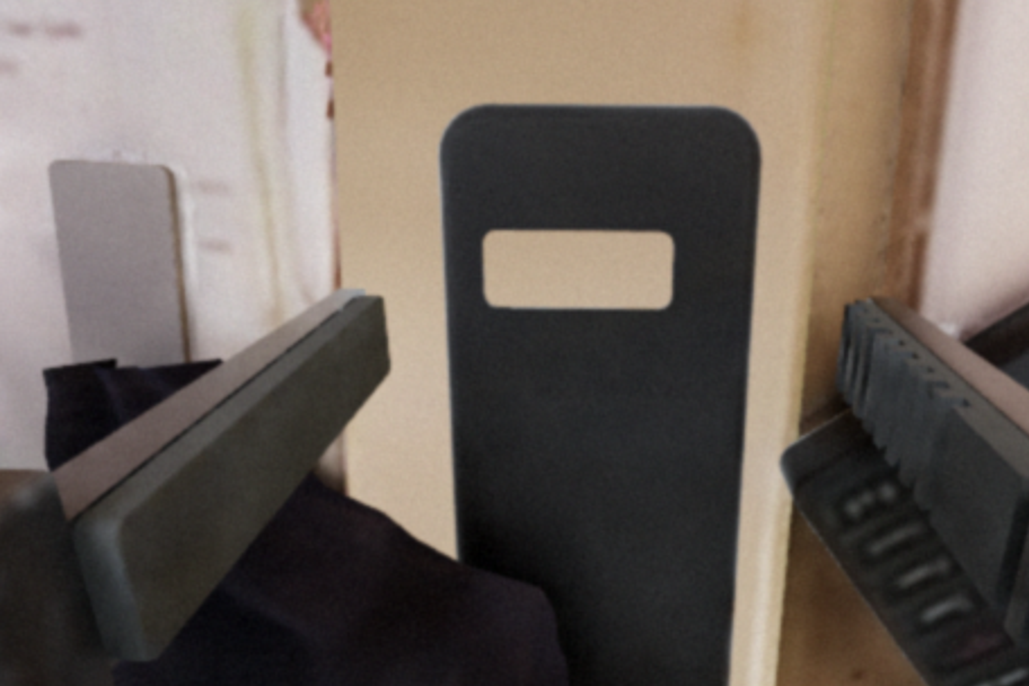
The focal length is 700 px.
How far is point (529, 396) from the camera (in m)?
0.11
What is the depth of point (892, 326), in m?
0.08
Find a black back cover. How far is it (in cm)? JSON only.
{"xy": [617, 447], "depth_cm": 11.0}
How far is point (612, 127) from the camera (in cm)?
9.8
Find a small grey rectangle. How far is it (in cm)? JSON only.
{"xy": [109, 319], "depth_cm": 11.3}
